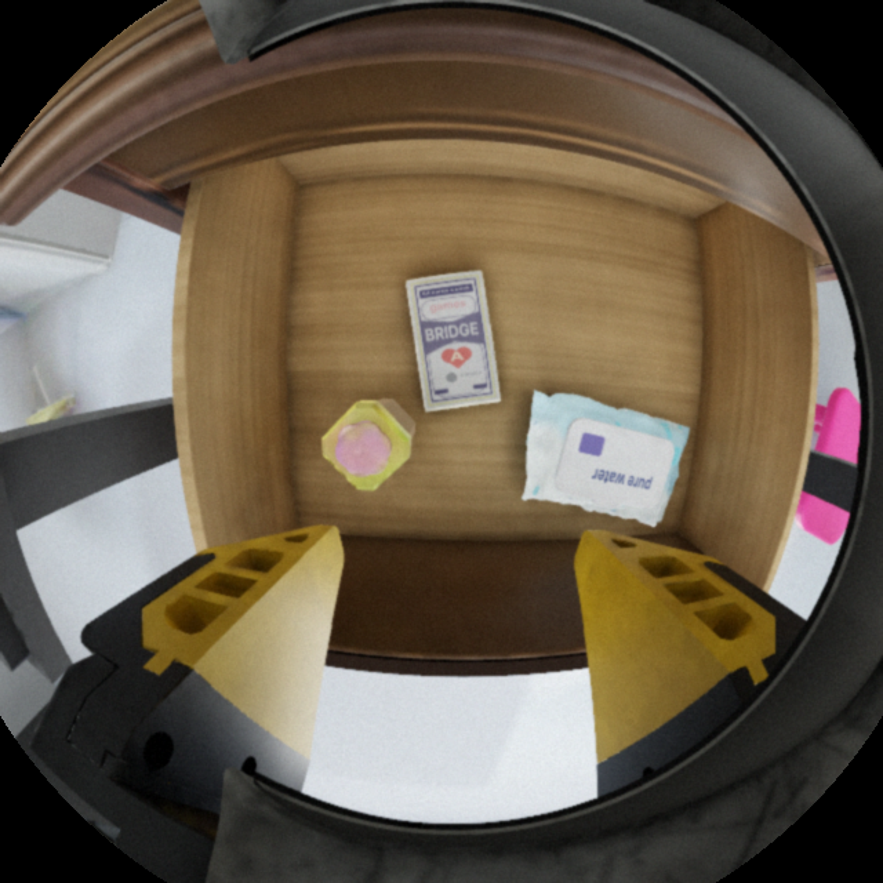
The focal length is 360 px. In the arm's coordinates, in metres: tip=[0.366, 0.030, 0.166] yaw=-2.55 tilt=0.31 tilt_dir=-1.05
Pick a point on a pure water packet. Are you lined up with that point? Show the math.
Pure water packet: at (629, 460)
Where the gripper would land: (451, 430)
Offset right in the picture ≈ 0.130 m
Offset up in the picture ≈ -0.011 m
Picture right, in the arm's axes = (cos(yaw), sin(yaw)) = (cos(-2.55), sin(-2.55)) = (-0.830, -0.558)
Picture up, in the arm's axes = (-sin(yaw), cos(yaw)) = (0.558, -0.830)
Move = offset right · picture right + offset up · picture up = 0.130 · (-0.830, -0.558) + (-0.011) · (0.558, -0.830) = (-0.114, -0.063) m
New position = tip + move = (0.366, 0.030) + (-0.114, -0.063) = (0.252, -0.033) m
Length of the move = √((-0.114)² + (-0.063)²) = 0.130 m
Lined up (within 0.02 m)? 0.130 ≥ 0.02, so no
